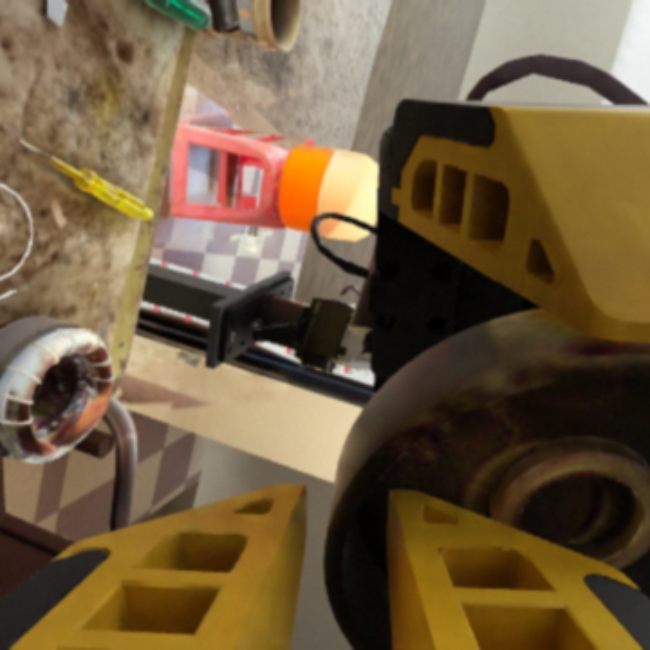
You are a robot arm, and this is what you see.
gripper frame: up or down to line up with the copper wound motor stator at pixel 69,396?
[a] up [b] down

b

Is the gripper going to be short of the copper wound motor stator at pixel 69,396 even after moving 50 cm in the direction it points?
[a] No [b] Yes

a

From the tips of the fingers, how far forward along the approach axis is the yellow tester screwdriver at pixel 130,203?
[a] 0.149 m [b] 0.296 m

b

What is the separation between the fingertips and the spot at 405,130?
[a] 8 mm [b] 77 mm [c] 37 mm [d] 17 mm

b

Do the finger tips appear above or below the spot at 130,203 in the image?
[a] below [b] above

a

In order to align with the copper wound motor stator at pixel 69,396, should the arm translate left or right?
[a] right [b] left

b

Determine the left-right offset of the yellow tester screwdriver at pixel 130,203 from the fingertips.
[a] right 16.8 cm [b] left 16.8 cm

b

